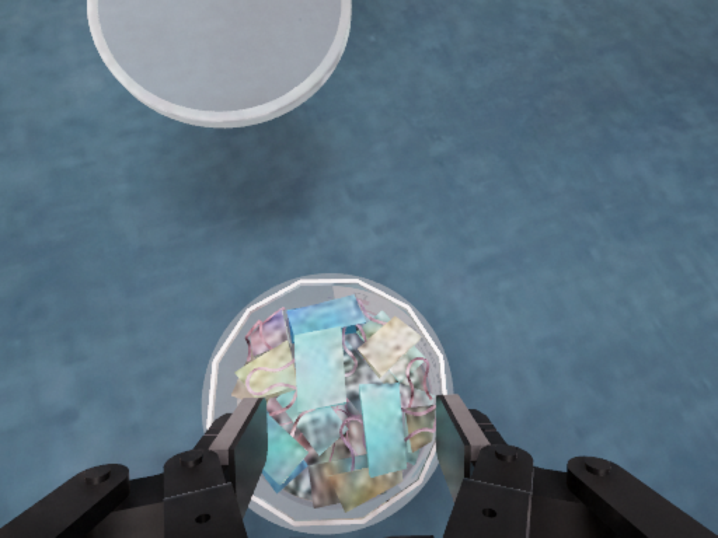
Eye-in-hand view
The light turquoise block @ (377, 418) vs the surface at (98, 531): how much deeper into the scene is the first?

by 79 mm

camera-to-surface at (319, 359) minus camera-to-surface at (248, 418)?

By about 52 mm.

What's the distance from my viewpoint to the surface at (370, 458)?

I'd estimate 166 mm.

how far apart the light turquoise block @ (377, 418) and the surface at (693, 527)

I'd say 107 mm.

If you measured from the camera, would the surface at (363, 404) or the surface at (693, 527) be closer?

That would be the surface at (693, 527).

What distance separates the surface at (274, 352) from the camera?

Maybe 185 mm.

